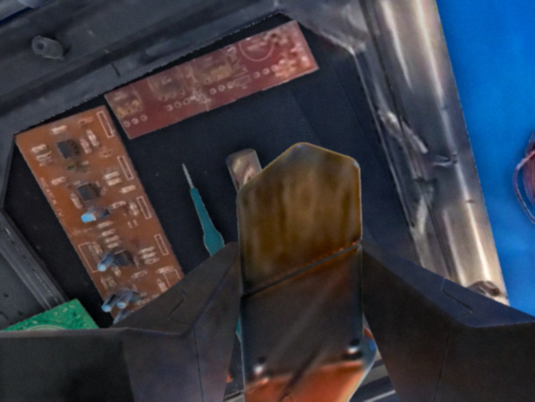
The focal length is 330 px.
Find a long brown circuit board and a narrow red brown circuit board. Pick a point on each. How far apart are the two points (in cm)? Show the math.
Long brown circuit board: at (116, 219), depth ~ 19.5 cm
Narrow red brown circuit board: at (194, 85), depth ~ 17.5 cm
Offset in the image plane ~ 8.8 cm
Depth offset = 19.5 - 17.5 = 2.0 cm
Total distance = sqrt(offset in the image plane**2 + depth offset**2) = sqrt(8.8**2 + 2.0**2) = 9.0 cm
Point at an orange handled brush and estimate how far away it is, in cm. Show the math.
Pixel: (300, 228)
Edges: (241, 276), (361, 270)
Size in pixels = sqrt((361 - 241)**2 + (276 - 270)**2) = 120 px
True size ~ 3.6 cm
Depth = focal length * true size / size in pixels = 330 * 3.6 / 120 = 9.9 cm
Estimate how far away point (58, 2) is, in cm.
15.1
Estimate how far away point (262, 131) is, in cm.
18.7
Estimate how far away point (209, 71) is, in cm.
17.4
